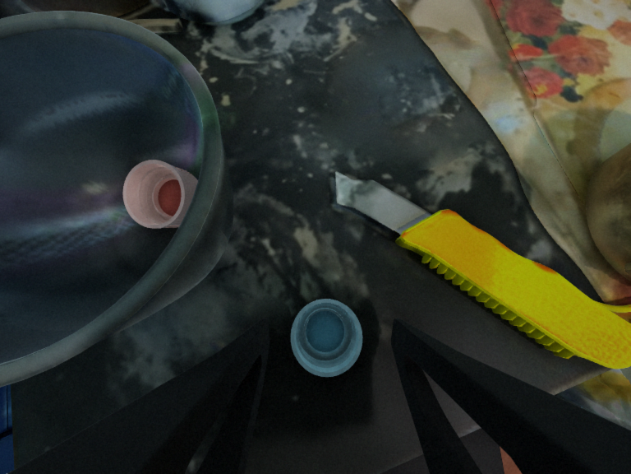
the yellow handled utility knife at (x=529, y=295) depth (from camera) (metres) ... 0.103
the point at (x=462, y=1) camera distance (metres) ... 0.167
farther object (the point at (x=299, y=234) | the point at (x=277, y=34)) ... point at (x=277, y=34)
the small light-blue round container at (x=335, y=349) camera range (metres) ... 0.105
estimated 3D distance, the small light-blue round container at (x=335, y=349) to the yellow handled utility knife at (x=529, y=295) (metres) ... 0.096
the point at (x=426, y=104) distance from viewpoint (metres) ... 0.145
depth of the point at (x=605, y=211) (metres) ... 0.113
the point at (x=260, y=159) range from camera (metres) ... 0.134
